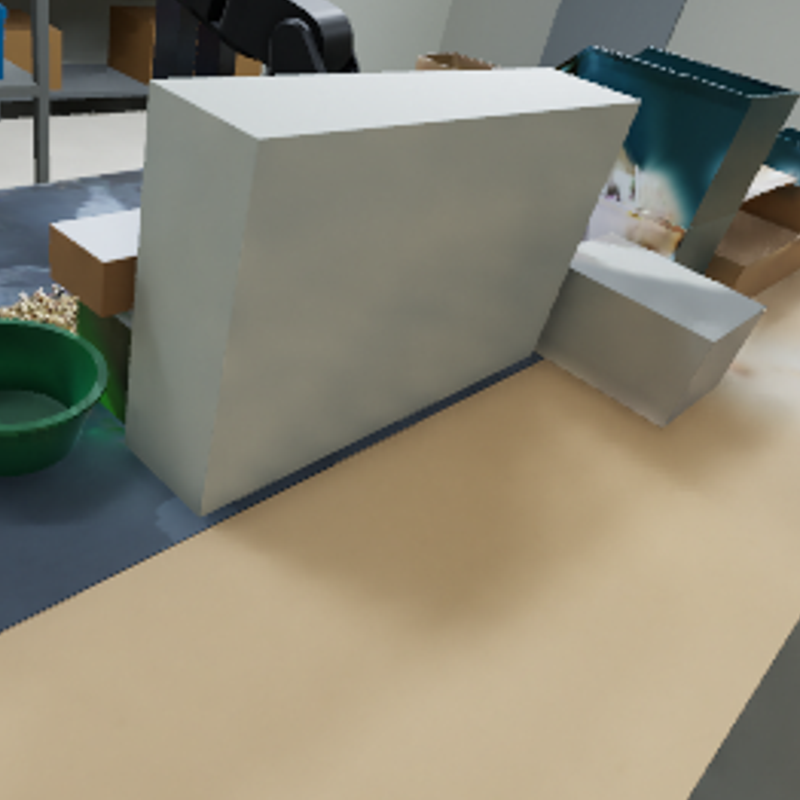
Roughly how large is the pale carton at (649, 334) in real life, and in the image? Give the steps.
Actual span ~ 16.3 cm
Edge pixels: (559, 289), (725, 372)
Span in the image = sqrt((725 - 559)**2 + (372 - 289)**2) = 186 px
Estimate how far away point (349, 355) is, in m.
0.46
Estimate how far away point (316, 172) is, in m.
0.35
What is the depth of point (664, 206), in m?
0.69
